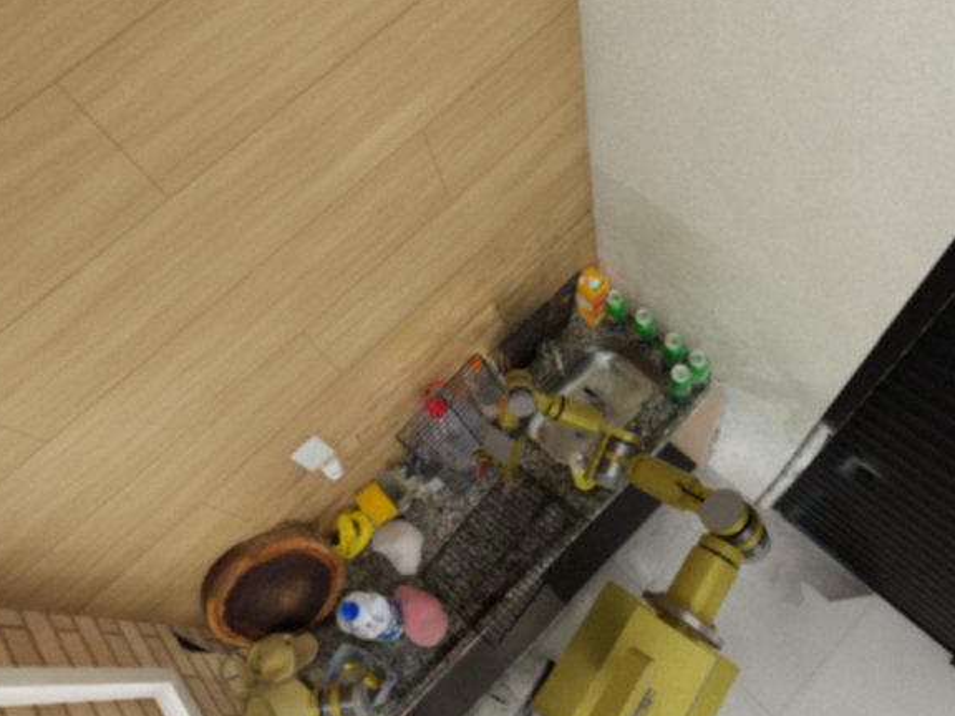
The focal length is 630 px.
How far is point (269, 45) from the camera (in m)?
0.84
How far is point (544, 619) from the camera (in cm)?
241.6
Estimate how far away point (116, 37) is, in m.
0.72
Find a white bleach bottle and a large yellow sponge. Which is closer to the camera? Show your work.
White bleach bottle: at (370, 619), depth ≈ 152.4 cm
Large yellow sponge: at (373, 494), depth ≈ 176.0 cm
Depths: 152.4 < 176.0
Closer: white bleach bottle
